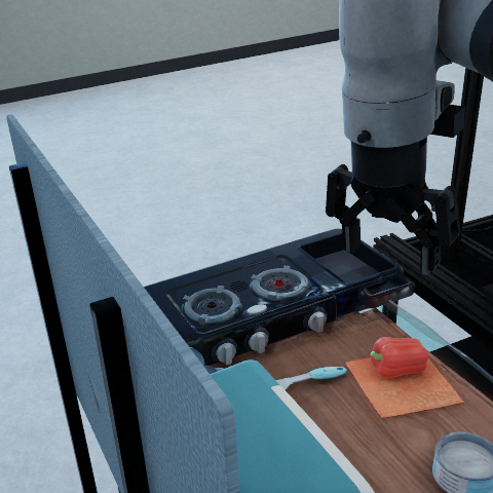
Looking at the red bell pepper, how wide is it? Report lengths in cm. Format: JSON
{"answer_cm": 4.7}

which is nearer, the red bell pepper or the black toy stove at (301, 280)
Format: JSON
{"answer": "red bell pepper"}

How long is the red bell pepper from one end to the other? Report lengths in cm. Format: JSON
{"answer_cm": 7.0}

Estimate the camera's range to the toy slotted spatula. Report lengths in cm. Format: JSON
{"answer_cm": 83.7}

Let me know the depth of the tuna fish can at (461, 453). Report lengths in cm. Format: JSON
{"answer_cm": 69.4}

